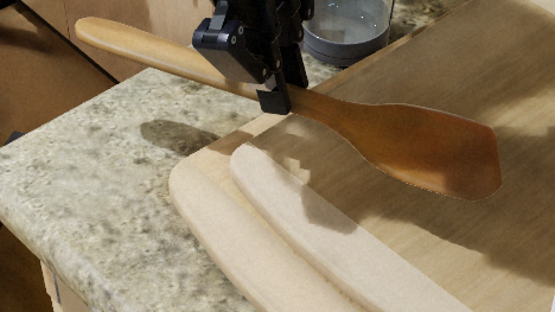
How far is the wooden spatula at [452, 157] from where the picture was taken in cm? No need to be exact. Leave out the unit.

86

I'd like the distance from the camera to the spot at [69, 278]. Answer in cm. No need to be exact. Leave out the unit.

91

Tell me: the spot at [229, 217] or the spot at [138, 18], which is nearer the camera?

spot at [229, 217]

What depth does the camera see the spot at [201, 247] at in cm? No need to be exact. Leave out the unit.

92

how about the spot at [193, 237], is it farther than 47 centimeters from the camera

Yes.

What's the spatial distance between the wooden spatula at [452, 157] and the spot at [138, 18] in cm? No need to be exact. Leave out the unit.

121

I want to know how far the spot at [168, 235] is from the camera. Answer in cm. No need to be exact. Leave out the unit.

93

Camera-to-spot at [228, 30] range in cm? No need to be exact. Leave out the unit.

81

